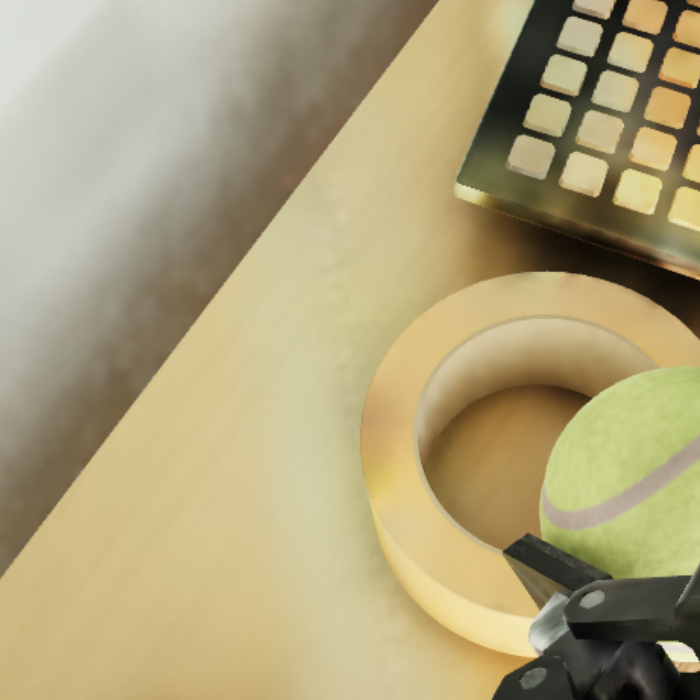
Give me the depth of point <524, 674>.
Roughly 183mm
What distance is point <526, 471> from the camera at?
Roughly 369mm
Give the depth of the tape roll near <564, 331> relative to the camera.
Roughly 346mm
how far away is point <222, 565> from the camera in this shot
Roughly 363mm
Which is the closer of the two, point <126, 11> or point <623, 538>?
Point <623, 538>
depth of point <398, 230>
Roughly 416mm
